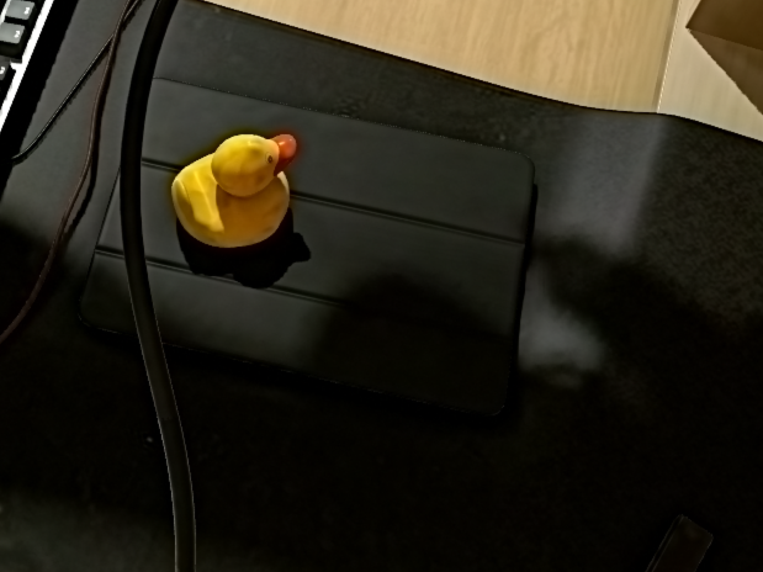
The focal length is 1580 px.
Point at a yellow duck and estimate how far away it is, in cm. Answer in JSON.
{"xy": [204, 194], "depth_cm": 93.3}
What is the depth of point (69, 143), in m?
0.993
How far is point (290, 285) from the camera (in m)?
0.934
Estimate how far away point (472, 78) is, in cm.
103.5
